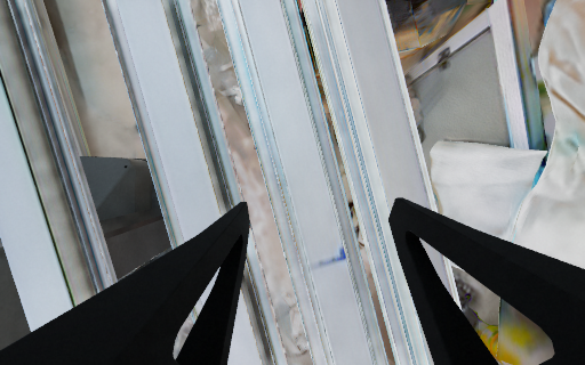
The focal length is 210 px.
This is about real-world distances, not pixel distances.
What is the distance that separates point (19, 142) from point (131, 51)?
129 mm

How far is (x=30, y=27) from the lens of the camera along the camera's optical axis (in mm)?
214

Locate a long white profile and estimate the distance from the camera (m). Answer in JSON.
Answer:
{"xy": [259, 74], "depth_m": 0.210}

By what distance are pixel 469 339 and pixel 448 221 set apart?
38mm

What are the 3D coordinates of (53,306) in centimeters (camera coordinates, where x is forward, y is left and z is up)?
(19.6, 22.2, -11.5)

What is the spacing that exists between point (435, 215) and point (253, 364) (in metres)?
0.242

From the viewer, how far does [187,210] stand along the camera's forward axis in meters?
0.207

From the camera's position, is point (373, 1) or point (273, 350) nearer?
point (373, 1)

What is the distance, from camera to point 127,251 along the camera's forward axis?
50.0cm

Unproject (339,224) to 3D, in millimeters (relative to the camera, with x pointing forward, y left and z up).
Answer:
(240, -54, -48)

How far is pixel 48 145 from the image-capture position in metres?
0.215

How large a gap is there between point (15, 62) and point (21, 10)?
5.7 cm

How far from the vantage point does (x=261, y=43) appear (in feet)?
0.689

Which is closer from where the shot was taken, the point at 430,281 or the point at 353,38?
the point at 430,281

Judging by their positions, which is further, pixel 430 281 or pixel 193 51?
pixel 193 51

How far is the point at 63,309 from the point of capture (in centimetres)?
19.6

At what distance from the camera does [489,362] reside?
6.4 cm

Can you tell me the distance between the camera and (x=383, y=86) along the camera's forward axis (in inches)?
7.89
